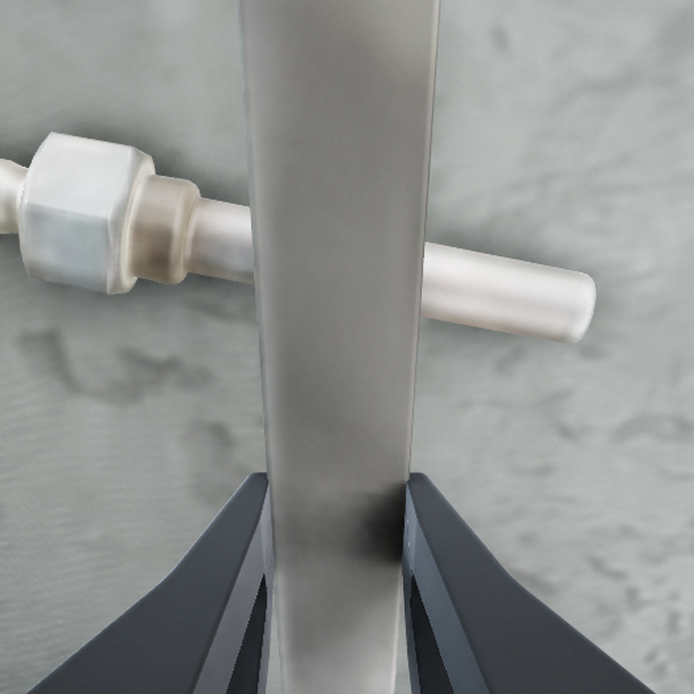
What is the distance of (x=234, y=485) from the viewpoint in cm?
16.6

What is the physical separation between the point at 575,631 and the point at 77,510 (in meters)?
0.131

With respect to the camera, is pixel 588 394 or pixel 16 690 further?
pixel 16 690

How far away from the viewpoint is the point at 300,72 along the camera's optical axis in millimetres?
77

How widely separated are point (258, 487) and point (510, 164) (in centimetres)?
7.7

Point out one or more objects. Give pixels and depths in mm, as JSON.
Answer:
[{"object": "metal tube", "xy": [148, 226], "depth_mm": 120}]

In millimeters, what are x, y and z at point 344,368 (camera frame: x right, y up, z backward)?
(0, -3, -96)

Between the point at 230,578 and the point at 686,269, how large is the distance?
112 mm

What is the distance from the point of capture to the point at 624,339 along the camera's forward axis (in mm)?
153

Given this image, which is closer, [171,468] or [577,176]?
[577,176]

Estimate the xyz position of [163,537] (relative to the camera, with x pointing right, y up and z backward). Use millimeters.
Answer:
(-43, -44, -172)

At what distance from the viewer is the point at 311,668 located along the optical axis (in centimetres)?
12.8

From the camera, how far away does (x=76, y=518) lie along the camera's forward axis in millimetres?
170

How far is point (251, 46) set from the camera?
75mm

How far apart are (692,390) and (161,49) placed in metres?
0.124

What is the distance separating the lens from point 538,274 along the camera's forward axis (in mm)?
130

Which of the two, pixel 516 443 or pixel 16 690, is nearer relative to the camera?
pixel 516 443

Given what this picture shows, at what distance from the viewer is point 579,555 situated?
0.569 feet
